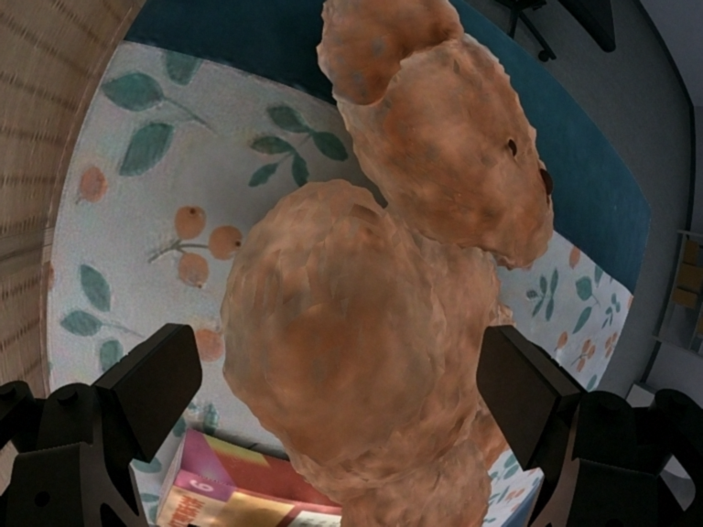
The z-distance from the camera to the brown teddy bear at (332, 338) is 80 mm.
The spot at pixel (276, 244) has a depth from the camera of 91 mm.
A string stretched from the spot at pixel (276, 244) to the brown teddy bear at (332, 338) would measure 33 mm.
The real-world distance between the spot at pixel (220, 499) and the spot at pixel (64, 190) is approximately 246 mm.
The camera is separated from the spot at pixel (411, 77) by 119 mm.
